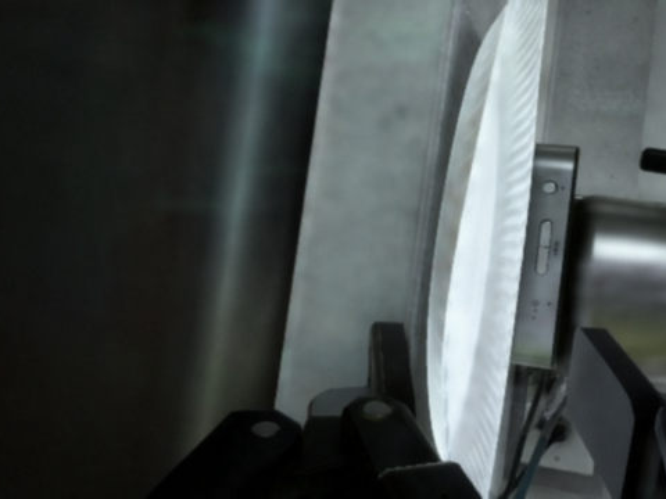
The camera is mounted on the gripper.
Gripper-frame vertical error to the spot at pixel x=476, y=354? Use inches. down by 3 in
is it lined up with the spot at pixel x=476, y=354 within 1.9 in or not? nope
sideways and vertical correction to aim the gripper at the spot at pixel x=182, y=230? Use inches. left by 3 in, up by 0 in
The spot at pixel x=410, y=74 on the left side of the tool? yep
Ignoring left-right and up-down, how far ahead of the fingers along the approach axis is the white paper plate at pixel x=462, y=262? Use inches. roughly 3 in
